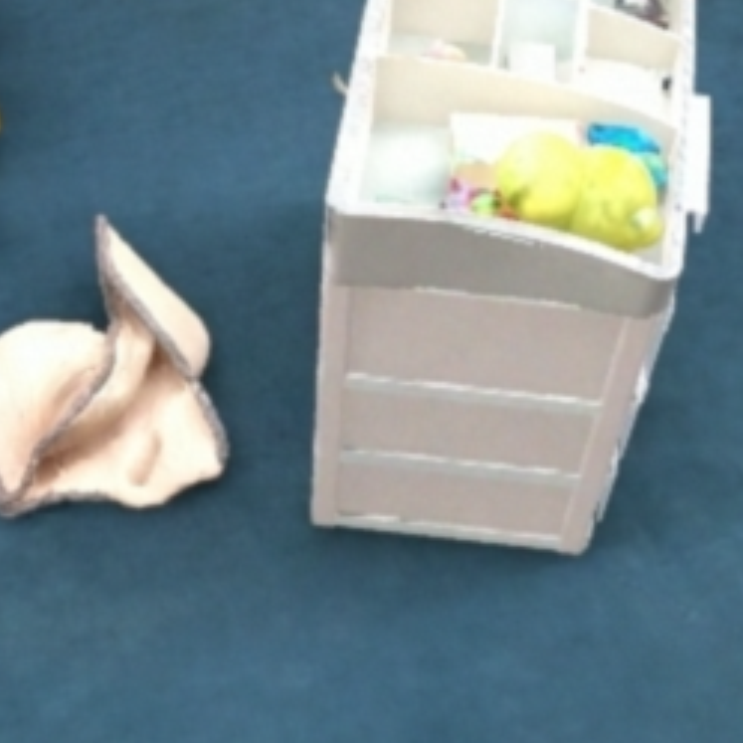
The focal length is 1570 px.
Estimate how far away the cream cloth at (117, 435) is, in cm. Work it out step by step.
Real size ≈ 11.4 cm
Edge pixels: (17, 328), (173, 495)
Size in pixels = √((173 - 17)² + (495 - 328)²) = 229 px
Distance from the camera = focal length × real size / size in pixels = 1570 × 11.4 / 229 = 78.2 cm
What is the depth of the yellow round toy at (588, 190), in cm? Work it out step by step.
Real size ≈ 6.4 cm
Edge pixels: (498, 163), (656, 210)
Size in pixels = √((656 - 498)² + (210 - 163)²) = 165 px
Distance from the camera = focal length × real size / size in pixels = 1570 × 6.4 / 165 = 60.9 cm
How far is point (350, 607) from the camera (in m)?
0.751
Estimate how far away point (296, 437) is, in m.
0.805
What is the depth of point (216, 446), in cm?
77.3
